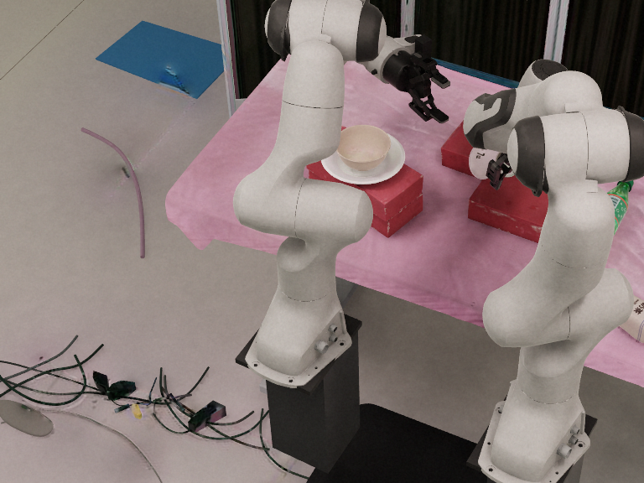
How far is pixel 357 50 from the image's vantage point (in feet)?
7.868

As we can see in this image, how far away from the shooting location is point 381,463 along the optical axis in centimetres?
313.0

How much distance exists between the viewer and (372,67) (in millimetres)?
2833

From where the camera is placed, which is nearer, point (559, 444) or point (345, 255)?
point (559, 444)

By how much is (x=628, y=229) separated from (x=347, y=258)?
0.600 meters

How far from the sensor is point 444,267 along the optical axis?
279.1 centimetres

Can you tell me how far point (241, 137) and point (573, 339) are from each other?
1120 millimetres

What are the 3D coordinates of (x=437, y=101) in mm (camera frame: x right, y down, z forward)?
(271, -330, 3167)

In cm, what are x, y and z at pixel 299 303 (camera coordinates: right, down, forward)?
(-4.2, 11.8, 255.1)

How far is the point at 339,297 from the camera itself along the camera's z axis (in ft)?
11.956

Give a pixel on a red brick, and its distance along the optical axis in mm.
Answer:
[377, 225], 2857 mm

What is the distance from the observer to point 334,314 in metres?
2.591

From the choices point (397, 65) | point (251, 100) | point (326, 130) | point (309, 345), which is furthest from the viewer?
point (251, 100)

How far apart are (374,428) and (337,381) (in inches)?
20.08

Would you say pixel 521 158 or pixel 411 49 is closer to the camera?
pixel 521 158

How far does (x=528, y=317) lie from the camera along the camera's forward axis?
2182 mm

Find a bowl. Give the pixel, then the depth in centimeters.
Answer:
(368, 148), 287.3 centimeters

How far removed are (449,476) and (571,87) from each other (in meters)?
1.291

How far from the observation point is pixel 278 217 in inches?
94.58
